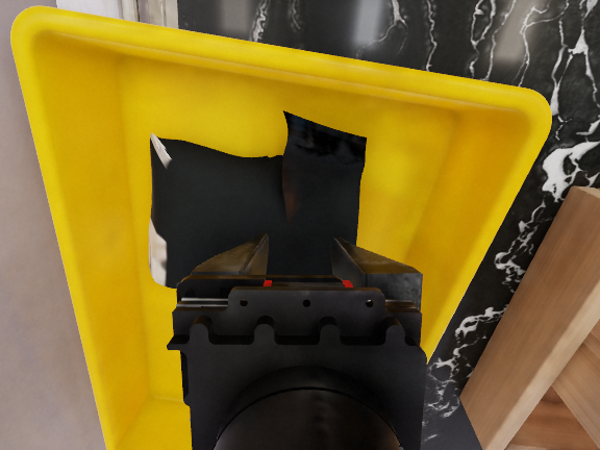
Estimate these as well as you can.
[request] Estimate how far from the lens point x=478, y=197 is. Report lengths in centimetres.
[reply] 17.4
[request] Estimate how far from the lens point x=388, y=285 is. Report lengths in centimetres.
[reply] 11.7
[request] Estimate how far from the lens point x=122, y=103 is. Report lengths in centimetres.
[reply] 19.9
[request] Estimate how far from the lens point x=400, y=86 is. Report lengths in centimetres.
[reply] 13.8
